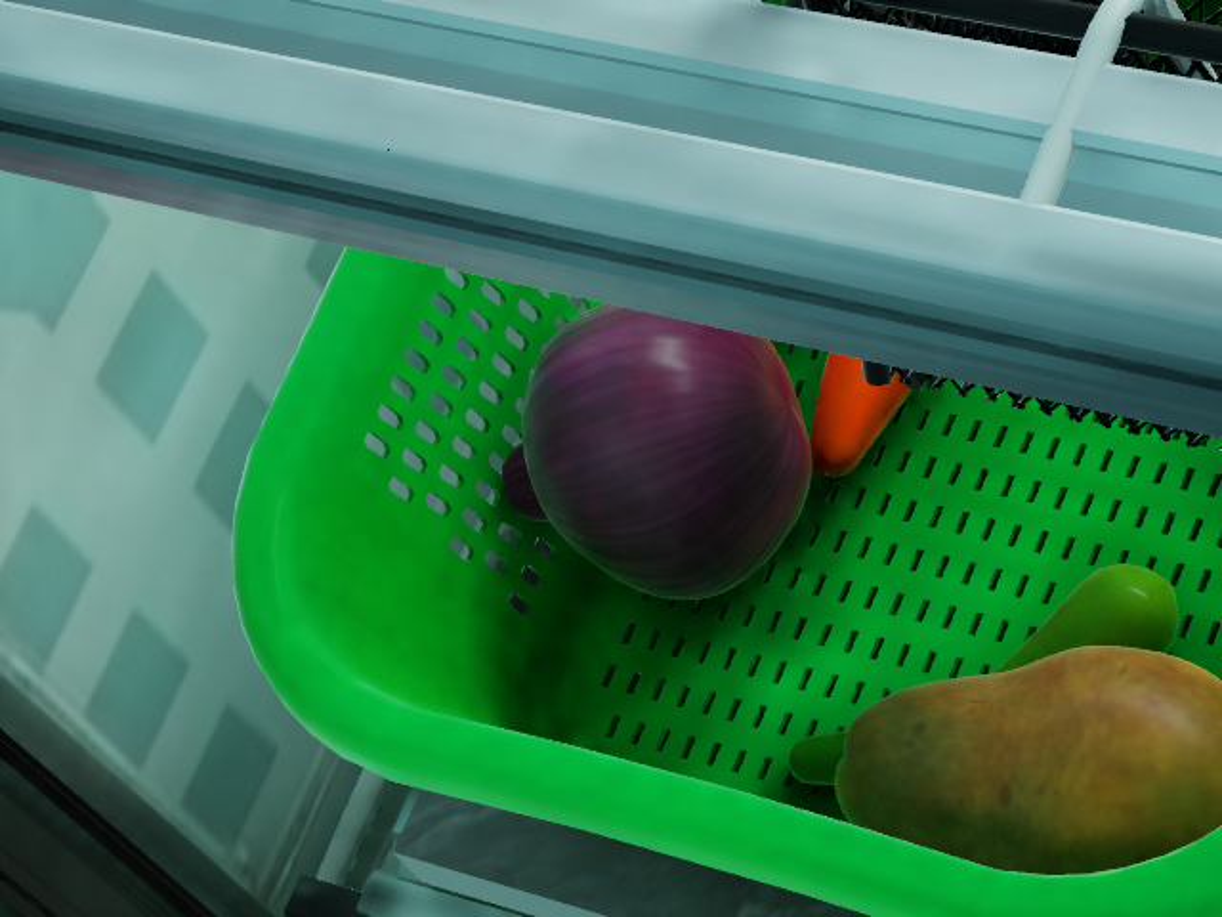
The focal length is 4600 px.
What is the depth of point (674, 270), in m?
0.553
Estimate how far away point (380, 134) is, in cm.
55.5
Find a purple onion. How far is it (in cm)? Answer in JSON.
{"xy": [718, 482], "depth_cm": 98.0}
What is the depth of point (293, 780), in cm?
109.8
